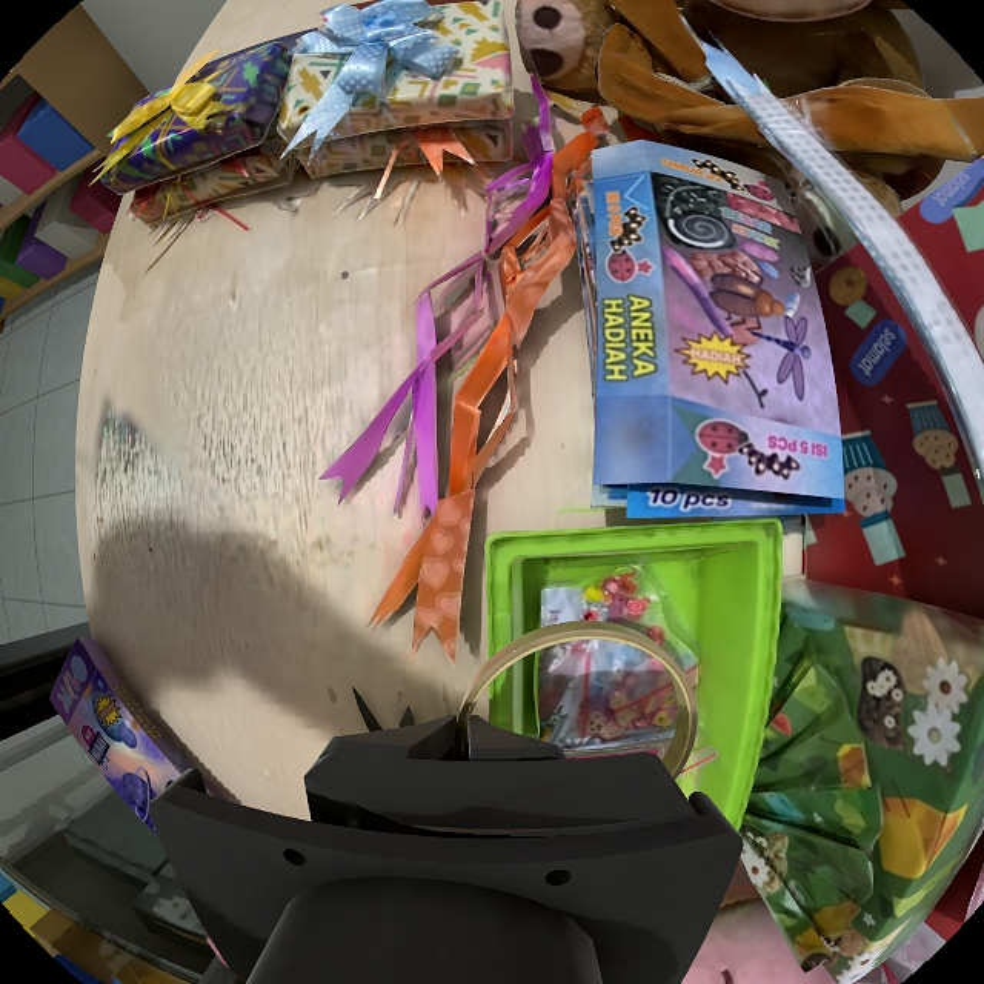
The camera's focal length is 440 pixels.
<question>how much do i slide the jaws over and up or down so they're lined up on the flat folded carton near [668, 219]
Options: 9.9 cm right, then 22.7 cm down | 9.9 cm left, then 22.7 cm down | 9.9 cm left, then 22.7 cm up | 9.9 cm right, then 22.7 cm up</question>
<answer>9.9 cm right, then 22.7 cm up</answer>
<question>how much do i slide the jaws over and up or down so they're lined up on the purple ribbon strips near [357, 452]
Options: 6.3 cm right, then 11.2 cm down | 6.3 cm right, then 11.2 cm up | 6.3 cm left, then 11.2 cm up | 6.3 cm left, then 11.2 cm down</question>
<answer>6.3 cm left, then 11.2 cm up</answer>
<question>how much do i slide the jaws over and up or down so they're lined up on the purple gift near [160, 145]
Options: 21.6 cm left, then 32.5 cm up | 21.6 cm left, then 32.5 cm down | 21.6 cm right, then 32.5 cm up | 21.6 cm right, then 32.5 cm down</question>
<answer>21.6 cm left, then 32.5 cm up</answer>
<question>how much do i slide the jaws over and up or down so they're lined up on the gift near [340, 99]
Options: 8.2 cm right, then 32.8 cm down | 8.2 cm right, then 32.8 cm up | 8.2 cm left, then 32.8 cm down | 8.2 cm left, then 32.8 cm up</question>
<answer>8.2 cm left, then 32.8 cm up</answer>
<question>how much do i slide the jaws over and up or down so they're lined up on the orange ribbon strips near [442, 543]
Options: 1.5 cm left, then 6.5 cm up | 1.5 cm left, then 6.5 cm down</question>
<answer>1.5 cm left, then 6.5 cm up</answer>
